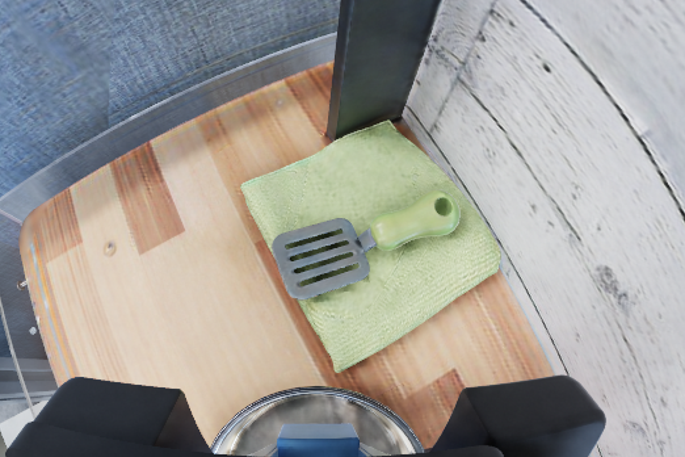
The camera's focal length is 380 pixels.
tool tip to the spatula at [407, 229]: 107mm
